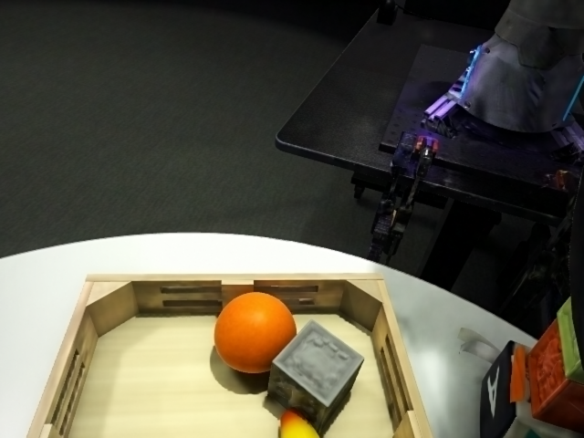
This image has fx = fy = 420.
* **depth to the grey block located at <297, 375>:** 0.329 meters
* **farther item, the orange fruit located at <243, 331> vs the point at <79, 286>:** the point at <79, 286>
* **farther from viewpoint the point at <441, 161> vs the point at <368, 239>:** the point at <368, 239>
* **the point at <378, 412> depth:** 0.366 meters
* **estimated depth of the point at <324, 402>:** 0.313 meters
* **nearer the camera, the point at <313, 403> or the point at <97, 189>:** the point at <313, 403>
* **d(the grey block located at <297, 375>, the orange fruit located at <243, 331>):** 0.056 meters
